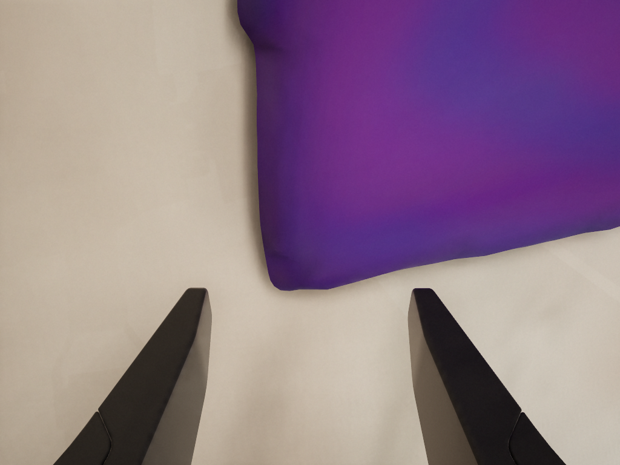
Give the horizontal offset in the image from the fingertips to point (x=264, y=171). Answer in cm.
1.1 cm left
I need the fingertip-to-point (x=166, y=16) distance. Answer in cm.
~7.1 cm
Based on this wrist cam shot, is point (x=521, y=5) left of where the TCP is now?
No
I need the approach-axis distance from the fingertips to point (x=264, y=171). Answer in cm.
~3.4 cm
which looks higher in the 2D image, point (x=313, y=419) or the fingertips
The fingertips
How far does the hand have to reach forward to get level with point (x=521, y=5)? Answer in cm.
~5.7 cm
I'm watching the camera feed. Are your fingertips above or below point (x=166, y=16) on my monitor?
Below
